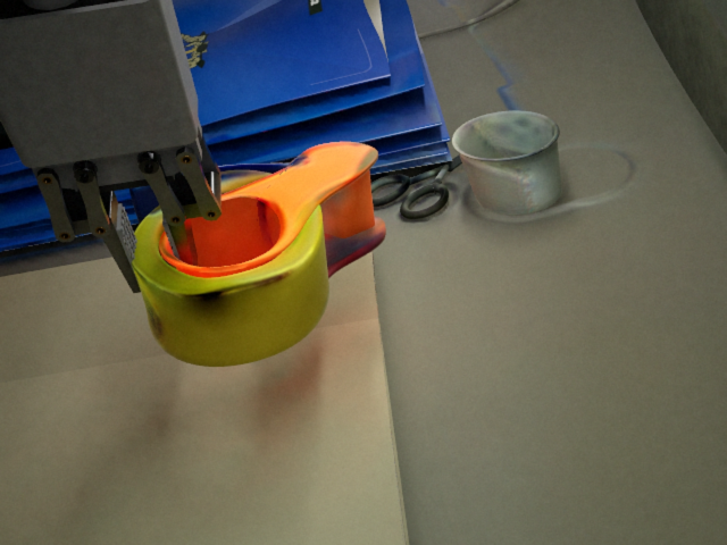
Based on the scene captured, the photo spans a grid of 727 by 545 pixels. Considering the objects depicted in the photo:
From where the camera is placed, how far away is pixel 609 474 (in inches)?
27.00

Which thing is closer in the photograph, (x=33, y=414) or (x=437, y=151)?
(x=33, y=414)

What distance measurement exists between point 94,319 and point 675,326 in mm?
408

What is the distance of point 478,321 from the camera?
0.819m

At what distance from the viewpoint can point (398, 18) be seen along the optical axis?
3.547 ft

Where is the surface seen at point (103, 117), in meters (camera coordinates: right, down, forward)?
(-0.130, -0.078, 0.607)

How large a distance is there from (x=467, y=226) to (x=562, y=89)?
22.0cm

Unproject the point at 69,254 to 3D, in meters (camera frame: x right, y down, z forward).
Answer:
(-0.238, -0.014, 0.980)

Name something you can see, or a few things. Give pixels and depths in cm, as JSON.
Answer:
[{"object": "small cup", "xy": [528, 160], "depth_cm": 88.6}, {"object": "black scissors", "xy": [457, 161], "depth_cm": 99.1}]

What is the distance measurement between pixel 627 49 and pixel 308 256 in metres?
0.532

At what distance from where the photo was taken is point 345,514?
2.229 ft

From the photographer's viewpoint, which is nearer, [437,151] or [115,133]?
[115,133]

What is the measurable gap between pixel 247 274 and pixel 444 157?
0.336m

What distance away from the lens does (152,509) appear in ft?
2.327

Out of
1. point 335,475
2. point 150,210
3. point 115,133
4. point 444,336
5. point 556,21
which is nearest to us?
point 115,133

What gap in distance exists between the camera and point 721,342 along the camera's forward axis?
76.0cm

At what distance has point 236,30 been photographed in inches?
43.10

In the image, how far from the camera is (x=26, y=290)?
927mm
